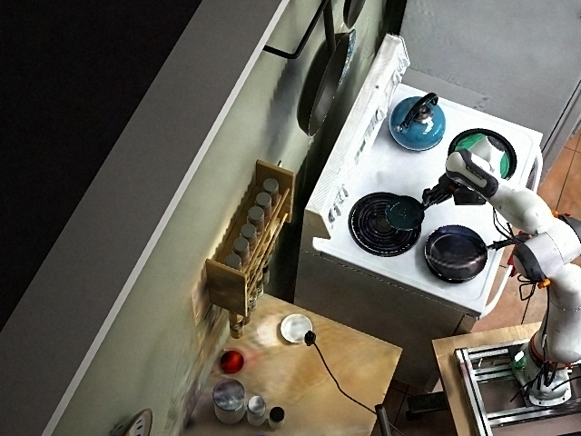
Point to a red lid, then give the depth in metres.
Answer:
[233,366], 2.810 metres

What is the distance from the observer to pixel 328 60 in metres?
2.166

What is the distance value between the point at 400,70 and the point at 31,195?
1.856 meters

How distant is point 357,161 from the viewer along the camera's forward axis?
2976 mm

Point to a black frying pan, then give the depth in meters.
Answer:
[445, 249], 3.019 meters

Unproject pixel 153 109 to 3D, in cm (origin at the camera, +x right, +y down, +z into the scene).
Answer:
(-26.3, -20.9, 174.9)

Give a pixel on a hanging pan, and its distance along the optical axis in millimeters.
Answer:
(318, 105), 2416 millimeters

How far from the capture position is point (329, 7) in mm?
2042

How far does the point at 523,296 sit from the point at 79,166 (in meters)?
2.081

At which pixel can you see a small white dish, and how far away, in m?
[291,330], 2.878 m

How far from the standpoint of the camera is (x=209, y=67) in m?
1.800

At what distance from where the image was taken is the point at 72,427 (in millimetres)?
1652

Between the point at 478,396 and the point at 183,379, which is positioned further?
the point at 478,396

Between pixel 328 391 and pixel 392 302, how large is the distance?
1.540 feet

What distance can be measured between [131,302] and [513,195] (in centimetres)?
125.1

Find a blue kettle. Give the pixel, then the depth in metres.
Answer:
(407,126), 3.111 metres

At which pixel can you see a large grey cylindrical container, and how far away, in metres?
(224, 400), 2.609 metres

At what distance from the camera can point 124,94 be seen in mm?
4377

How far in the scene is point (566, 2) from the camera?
300.0cm

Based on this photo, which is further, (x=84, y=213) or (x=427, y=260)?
(x=427, y=260)

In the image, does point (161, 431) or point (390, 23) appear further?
point (390, 23)

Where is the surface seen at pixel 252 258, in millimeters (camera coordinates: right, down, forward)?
(-93, 100, 2244)

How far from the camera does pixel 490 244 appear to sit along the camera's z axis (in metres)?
2.988
